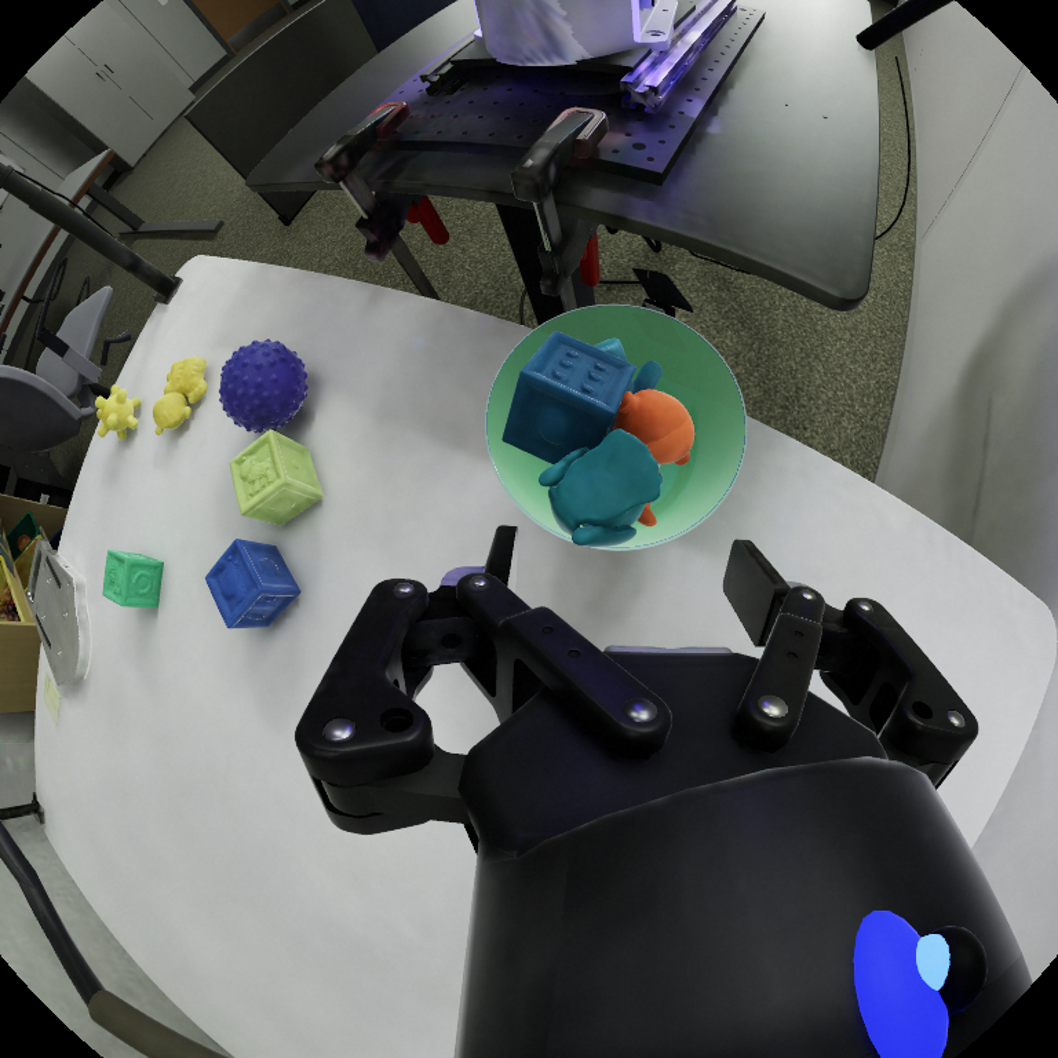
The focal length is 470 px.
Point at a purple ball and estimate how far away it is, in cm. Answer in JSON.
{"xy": [265, 385], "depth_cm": 33.0}
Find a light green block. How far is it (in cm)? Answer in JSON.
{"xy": [274, 478], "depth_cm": 33.1}
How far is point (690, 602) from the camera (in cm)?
30.8
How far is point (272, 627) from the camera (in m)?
0.372
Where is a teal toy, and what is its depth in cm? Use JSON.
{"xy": [610, 480], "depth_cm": 22.4}
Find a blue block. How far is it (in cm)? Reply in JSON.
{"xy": [569, 413], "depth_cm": 24.3}
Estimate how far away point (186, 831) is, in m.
0.368
